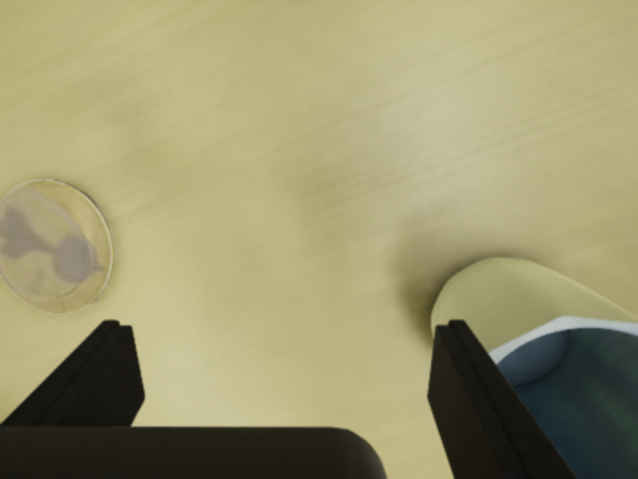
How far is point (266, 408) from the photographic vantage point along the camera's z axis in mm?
275

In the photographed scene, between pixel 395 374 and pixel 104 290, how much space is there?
19.5 cm

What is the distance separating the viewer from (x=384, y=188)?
0.792 feet

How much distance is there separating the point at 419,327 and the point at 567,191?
11.0 cm

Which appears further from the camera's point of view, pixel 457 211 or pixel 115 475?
pixel 457 211

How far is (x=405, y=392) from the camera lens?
0.848 ft

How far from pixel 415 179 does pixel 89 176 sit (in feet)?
0.671

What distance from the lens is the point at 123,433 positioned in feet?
0.073

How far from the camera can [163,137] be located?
0.257 metres

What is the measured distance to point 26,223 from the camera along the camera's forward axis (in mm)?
276

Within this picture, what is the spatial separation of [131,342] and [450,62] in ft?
0.683

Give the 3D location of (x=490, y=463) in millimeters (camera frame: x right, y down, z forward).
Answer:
(28, 36, 68)

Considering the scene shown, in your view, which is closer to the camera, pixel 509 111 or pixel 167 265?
pixel 509 111

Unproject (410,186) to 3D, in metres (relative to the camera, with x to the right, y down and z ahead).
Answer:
(0.052, -0.030, 0.239)

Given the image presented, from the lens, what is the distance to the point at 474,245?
0.783 feet

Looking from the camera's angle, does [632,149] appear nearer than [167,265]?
Yes

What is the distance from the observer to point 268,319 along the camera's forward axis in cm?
26.5
